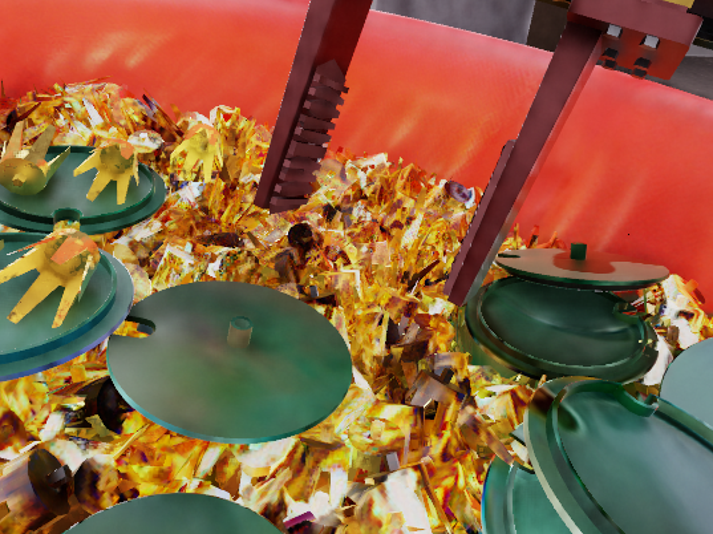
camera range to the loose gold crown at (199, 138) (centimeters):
30
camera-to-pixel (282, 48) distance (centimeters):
35
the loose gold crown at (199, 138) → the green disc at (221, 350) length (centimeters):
16
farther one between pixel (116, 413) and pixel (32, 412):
pixel (32, 412)
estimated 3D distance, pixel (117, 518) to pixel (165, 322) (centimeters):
7
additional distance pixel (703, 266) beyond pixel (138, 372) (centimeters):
10
